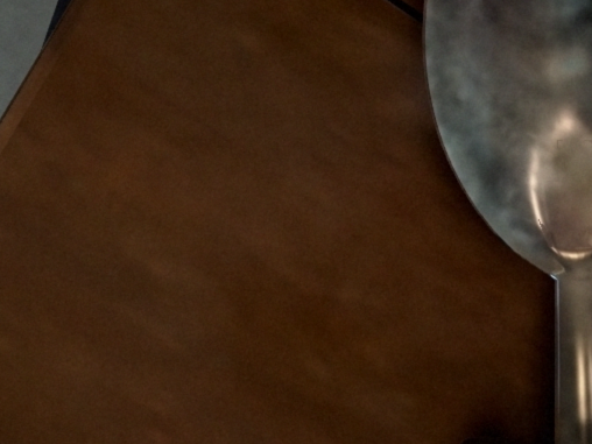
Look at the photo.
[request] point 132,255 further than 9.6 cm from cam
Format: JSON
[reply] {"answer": true}
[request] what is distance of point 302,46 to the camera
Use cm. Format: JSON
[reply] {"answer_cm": 15.5}
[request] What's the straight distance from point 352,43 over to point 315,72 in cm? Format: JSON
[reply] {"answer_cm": 0.6}
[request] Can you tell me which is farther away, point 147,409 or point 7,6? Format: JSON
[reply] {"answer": "point 7,6"}
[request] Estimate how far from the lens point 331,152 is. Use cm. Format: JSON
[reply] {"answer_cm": 15.7}
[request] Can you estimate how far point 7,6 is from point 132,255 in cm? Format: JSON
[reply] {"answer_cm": 80.2}
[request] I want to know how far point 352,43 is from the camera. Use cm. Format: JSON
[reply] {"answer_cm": 15.4}
